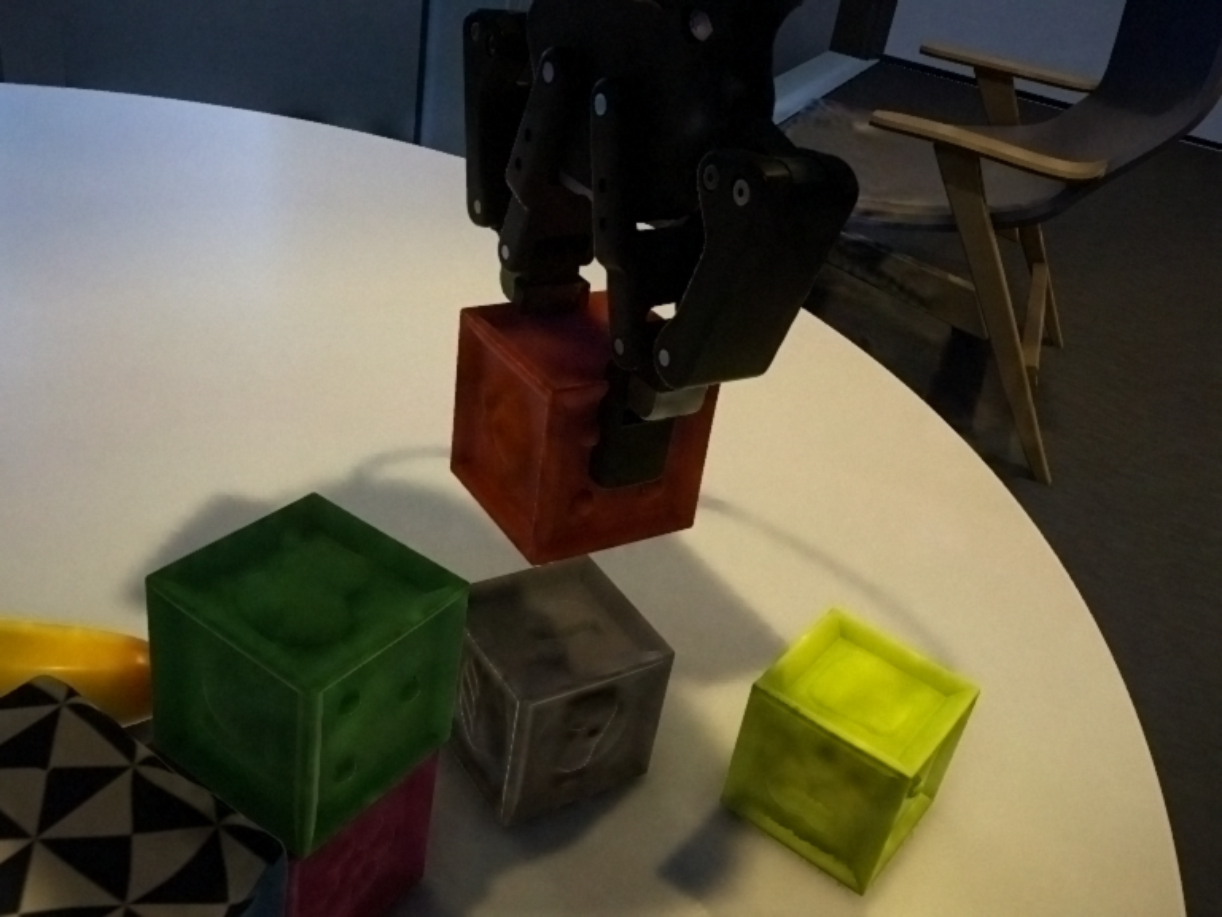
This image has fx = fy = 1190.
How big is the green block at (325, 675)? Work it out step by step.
Actual span ≈ 8.2 cm
Edges: (175, 560), (429, 754)
Apparent span = √((429 − 175)² + (754 − 560)²) = 320 px
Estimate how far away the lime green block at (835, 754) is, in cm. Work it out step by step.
Actual span ≈ 7.4 cm
Edges: (785, 846), (898, 643)
Apparent span = √((898 − 785)² + (846 − 643)²) = 232 px
Depth = focal length × actual span / apparent span = 1190 × 7.4 / 232 = 38.0 cm
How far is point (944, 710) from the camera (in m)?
0.365
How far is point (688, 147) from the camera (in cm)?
26.1
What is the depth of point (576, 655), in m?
0.361
